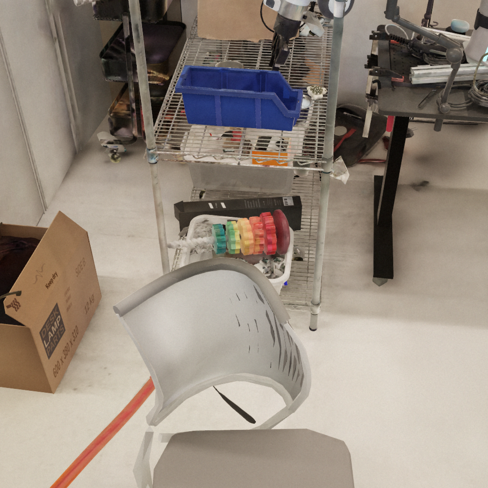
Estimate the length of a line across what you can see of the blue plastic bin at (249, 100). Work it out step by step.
Actual size ~ 17.3 cm
Edges: (236, 127), (240, 68)
Size in the image = sqrt((240 - 236)**2 + (127 - 68)**2) = 59 px
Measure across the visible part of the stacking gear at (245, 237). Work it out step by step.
Actual size ~ 12.2 cm
Edges: (243, 218), (248, 254)
Size in the image = sqrt((248 - 243)**2 + (254 - 218)**2) = 36 px
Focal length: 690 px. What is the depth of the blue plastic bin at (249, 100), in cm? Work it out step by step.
Distance = focal length * actual size / size in the image = 690 * 17.3 / 59 = 202.3 cm
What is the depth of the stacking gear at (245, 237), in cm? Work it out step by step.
Distance = focal length * actual size / size in the image = 690 * 12.2 / 36 = 233.8 cm
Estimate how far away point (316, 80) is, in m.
3.112
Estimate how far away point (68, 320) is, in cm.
226.4
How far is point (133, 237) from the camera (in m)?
2.789
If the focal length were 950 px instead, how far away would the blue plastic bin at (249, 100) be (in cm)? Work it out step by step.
Distance = focal length * actual size / size in the image = 950 * 17.3 / 59 = 278.6 cm
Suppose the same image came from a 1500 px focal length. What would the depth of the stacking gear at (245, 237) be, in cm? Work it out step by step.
Distance = focal length * actual size / size in the image = 1500 * 12.2 / 36 = 508.3 cm
